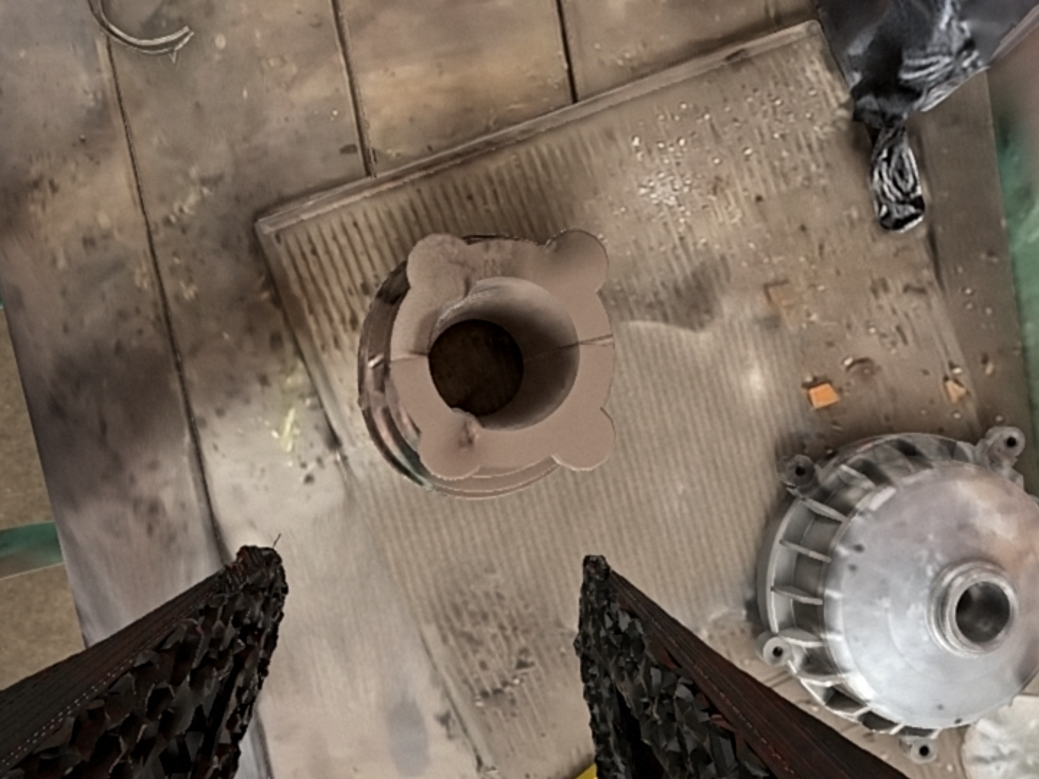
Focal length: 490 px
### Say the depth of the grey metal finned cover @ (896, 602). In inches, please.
The distance from the camera to the grey metal finned cover @ (896, 602) comes out to 11.1 in.

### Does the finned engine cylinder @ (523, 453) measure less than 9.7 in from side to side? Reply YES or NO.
YES.

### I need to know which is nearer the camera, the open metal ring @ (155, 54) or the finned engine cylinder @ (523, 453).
Out of the open metal ring @ (155, 54) and the finned engine cylinder @ (523, 453), closest to the camera is the finned engine cylinder.

